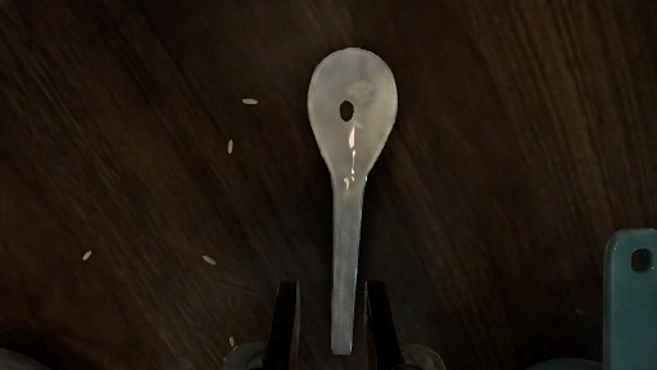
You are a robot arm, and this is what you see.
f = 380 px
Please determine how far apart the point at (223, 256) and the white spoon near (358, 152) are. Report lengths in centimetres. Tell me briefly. Close to 8 cm.
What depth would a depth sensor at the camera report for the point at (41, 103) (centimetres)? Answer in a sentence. The depth is 16 cm.
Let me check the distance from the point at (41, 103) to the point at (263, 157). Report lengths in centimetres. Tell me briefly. roughly 10 cm
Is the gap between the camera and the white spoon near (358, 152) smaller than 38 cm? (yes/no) yes
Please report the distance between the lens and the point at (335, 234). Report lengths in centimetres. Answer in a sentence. The camera is 17 cm from the point at (335, 234).
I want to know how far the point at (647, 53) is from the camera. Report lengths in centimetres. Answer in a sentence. It's roughly 16 cm from the lens.
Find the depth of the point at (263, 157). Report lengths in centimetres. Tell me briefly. 17 cm.
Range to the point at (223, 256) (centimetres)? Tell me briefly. 18 cm.
